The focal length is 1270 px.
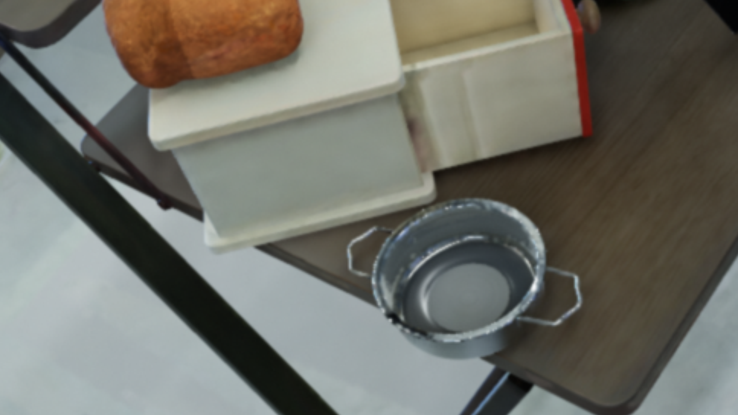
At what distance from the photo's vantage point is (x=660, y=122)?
2.583 feet

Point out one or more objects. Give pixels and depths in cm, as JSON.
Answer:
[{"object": "silver pot", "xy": [461, 250], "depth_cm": 76.2}, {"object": "orange rounded block", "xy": [185, 22], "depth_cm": 69.8}, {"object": "wooden chest", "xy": [505, 38], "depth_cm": 85.4}]

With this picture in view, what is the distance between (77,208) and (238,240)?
152mm

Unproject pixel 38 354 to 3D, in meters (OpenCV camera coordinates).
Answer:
(-0.447, 0.199, 1.734)

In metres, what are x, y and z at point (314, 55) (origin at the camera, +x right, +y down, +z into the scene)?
(-0.031, -0.088, 0.739)

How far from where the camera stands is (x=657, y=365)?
0.685 m

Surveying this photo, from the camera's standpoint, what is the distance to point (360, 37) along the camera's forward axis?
0.740 meters

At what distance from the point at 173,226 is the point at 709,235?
1.200 meters

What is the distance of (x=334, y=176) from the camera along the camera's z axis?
77.3 centimetres

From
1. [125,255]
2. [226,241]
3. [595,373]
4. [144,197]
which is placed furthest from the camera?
[144,197]

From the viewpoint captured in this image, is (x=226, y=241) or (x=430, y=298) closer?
(x=430, y=298)

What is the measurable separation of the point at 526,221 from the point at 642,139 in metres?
0.110

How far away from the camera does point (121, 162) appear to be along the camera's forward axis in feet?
2.792

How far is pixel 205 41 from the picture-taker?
705 millimetres

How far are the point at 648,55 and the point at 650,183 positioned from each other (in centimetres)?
10.9

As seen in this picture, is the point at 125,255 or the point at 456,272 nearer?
the point at 456,272

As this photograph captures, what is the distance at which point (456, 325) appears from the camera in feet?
2.389

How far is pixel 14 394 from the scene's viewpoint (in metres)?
1.699
